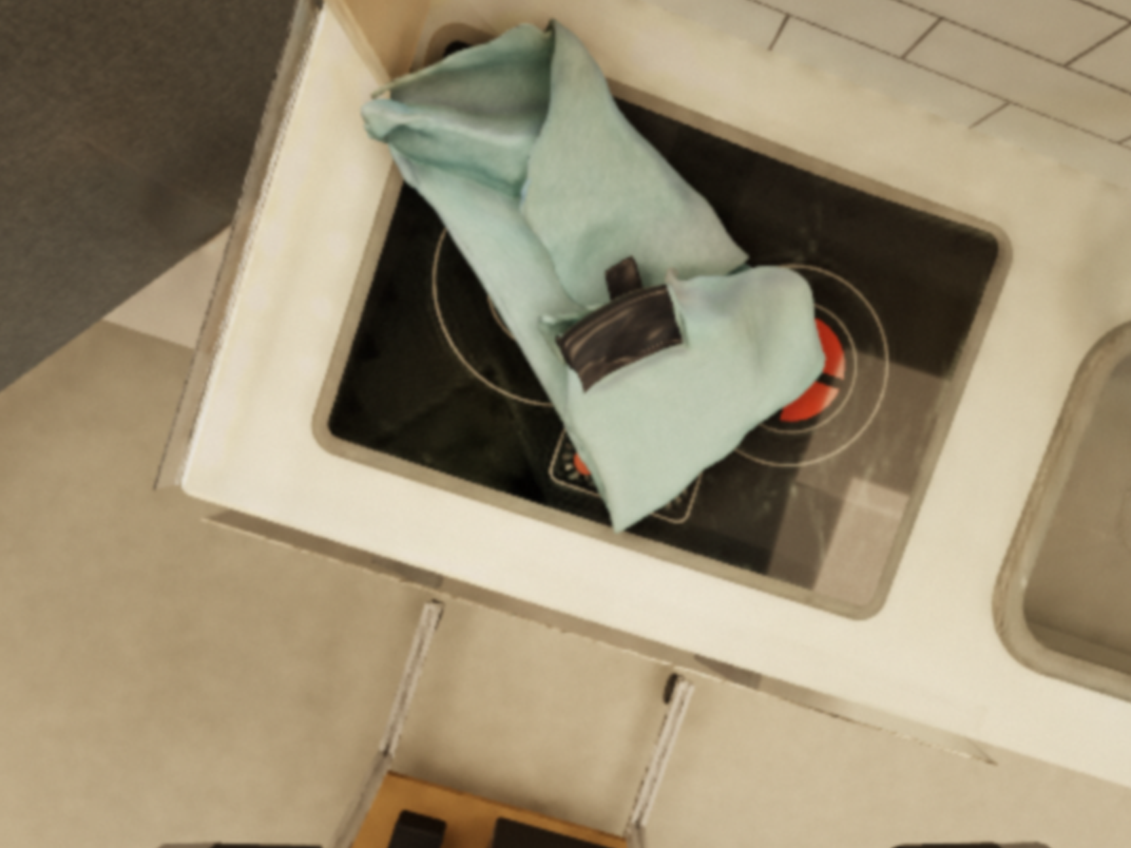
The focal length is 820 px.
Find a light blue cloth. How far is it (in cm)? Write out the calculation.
Position in the image: (511, 157)
Edge pixels: (485, 44), (735, 446)
Size in the image = √((735 − 485)² + (446 − 44)²) = 473 px
True size ≈ 19.6 cm
Distance = focal length × true size / size in the image = 820 × 19.6 / 473 = 34.0 cm
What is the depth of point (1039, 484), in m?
0.39
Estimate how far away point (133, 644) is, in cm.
105.3
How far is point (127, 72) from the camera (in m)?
0.64
